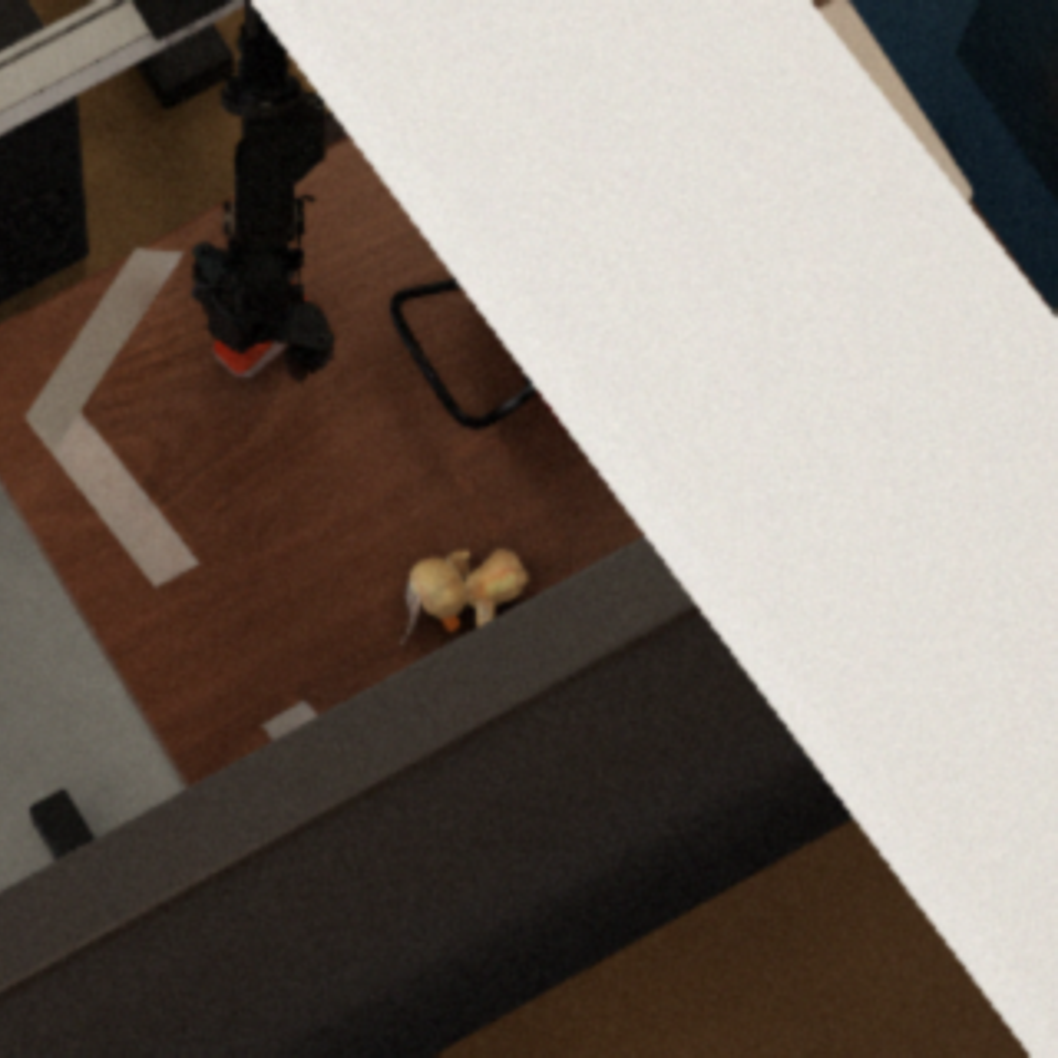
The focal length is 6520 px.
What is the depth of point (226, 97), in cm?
371.4
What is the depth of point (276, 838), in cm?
354.5
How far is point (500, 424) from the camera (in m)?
3.911
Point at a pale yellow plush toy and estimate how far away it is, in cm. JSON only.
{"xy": [487, 586], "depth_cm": 385.0}
